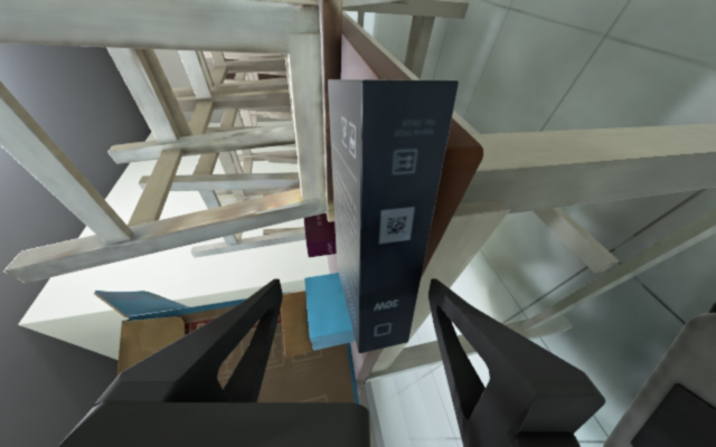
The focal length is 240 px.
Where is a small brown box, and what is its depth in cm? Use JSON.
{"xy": [294, 326], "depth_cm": 32.6}
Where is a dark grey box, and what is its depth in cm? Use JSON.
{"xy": [403, 140], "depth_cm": 9.1}
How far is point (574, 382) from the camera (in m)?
0.064
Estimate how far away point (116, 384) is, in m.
0.063
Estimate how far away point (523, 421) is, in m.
0.067
